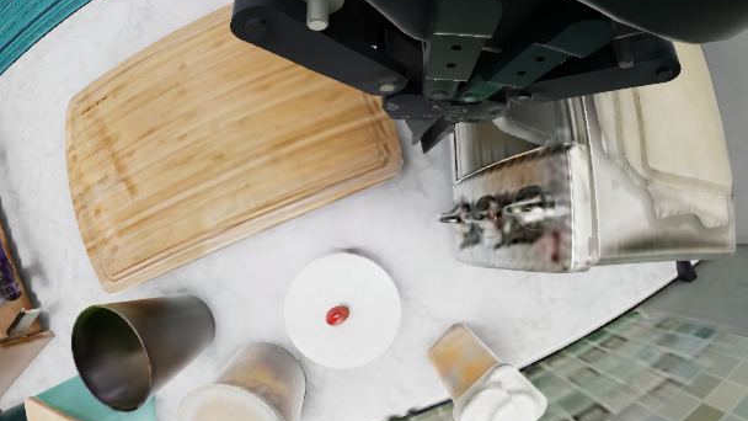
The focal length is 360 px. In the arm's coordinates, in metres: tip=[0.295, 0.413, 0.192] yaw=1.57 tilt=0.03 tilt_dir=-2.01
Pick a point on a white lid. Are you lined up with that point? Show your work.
White lid: at (351, 302)
Going straight down, the gripper lands at: (389, 187)
Error right in the picture ≈ -0.042 m
Error up in the picture ≈ -0.116 m
Picture right, in the arm's axes = (cos(yaw), sin(yaw)) = (cos(1.57), sin(1.57)) = (0.001, 1.000)
Picture up, in the arm's axes = (-sin(yaw), cos(yaw)) = (-1.000, 0.001)
Move = error right × picture right + error up × picture up = -0.042 × (0.001, 1.000) + (-0.116) × (-1.000, 0.001) = (0.116, -0.042) m
Goal = tip + move = (0.295, 0.413) + (0.116, -0.042) = (0.411, 0.371) m
Length of the move = √(0.116² + (-0.042)²) = 0.123 m
Lined up (within 0.02 m)? 0.123 ≥ 0.02, so no
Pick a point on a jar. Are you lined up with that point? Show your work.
Jar: at (256, 369)
Going straight down, the gripper lands at: (389, 187)
Error right in the picture ≈ -0.131 m
Error up in the picture ≈ -0.177 m
Picture right, in the arm's axes = (cos(yaw), sin(yaw)) = (cos(1.57), sin(1.57)) = (0.001, 1.000)
Picture up, in the arm's axes = (-sin(yaw), cos(yaw)) = (-1.000, 0.001)
Move = error right × picture right + error up × picture up = -0.131 × (0.001, 1.000) + (-0.177) × (-1.000, 0.001) = (0.177, -0.131) m
Goal = tip + move = (0.295, 0.413) + (0.177, -0.131) = (0.472, 0.282) m
Length of the move = √(0.177² + (-0.131)²) = 0.220 m
Lined up (within 0.02 m)? 0.220 ≥ 0.02, so no
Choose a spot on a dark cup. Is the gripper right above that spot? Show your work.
Dark cup: at (116, 352)
Going straight down, the gripper lands at: (389, 187)
Error right in the picture ≈ -0.278 m
Error up in the picture ≈ -0.168 m
Picture right, in the arm's axes = (cos(yaw), sin(yaw)) = (cos(1.57), sin(1.57)) = (0.001, 1.000)
Picture up, in the arm's axes = (-sin(yaw), cos(yaw)) = (-1.000, 0.001)
Move = error right × picture right + error up × picture up = -0.278 × (0.001, 1.000) + (-0.168) × (-1.000, 0.001) = (0.168, -0.278) m
Goal = tip + move = (0.295, 0.413) + (0.168, -0.278) = (0.463, 0.135) m
Length of the move = √(0.168² + (-0.278)²) = 0.325 m
Lined up (within 0.02 m)? 0.325 ≥ 0.02, so no
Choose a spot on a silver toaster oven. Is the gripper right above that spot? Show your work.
Silver toaster oven: at (516, 174)
Going straight down, the gripper lands at: (389, 187)
Error right in the picture ≈ 0.079 m
Error up in the picture ≈ -0.015 m (measured parallel to the ground, though from here the point appears above the landing spot)
Picture right, in the arm's axes = (cos(yaw), sin(yaw)) = (cos(1.57), sin(1.57)) = (0.001, 1.000)
Picture up, in the arm's axes = (-sin(yaw), cos(yaw)) = (-1.000, 0.001)
Move = error right × picture right + error up × picture up = 0.079 × (0.001, 1.000) + (-0.015) × (-1.000, 0.001) = (0.015, 0.079) m
Goal = tip + move = (0.295, 0.413) + (0.015, 0.079) = (0.310, 0.492) m
Length of the move = √(0.015² + 0.079²) = 0.080 m
Lined up (within 0.02 m)? 0.080 ≥ 0.02, so no
